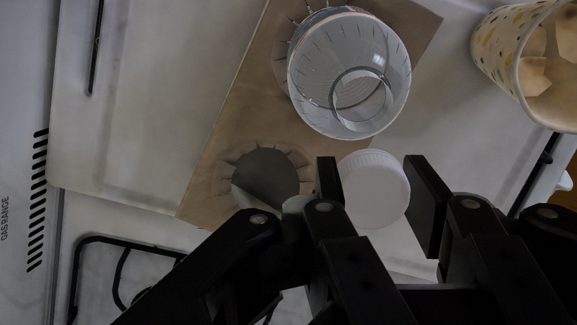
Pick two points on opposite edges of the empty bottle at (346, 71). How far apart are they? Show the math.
Actual size ≈ 7.1 cm
Endpoints: (332, 137), (361, 8)
Size in pixels = √((361 - 332)² + (137 - 8)²) = 132 px
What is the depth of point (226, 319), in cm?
10.5
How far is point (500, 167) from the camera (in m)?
0.421
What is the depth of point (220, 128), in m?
0.321
